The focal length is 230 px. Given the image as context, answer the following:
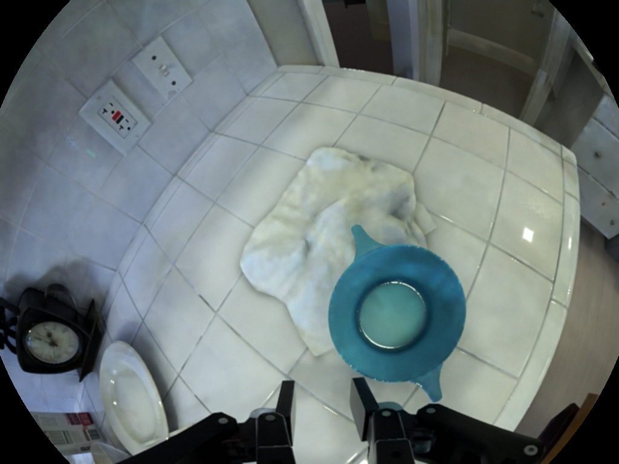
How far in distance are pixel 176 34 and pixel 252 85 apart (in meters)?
0.204

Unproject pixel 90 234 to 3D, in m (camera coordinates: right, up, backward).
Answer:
(-0.375, -0.005, -0.267)

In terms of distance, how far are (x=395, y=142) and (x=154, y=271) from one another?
0.399 m

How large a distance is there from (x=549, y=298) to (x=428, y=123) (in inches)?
10.68

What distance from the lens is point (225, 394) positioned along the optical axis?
0.203 meters

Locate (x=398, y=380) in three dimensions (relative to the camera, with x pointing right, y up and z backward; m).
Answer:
(0.058, -0.097, -0.120)

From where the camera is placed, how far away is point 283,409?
82 mm

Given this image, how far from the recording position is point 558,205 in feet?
0.551

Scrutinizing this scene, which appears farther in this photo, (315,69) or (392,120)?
(315,69)

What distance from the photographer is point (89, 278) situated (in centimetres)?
28.2

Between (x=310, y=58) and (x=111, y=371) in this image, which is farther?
(x=310, y=58)

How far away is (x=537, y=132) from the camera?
0.206 metres

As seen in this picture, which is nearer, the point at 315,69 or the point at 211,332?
the point at 211,332

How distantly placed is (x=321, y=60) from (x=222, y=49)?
0.315 meters

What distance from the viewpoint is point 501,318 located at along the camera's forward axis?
0.518ft

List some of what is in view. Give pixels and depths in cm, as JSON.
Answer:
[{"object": "black clock", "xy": [82, 347], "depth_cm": 25.2}, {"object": "white plate", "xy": [131, 393], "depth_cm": 22.1}]

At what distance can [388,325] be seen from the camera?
186 mm

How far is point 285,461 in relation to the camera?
0.142 feet
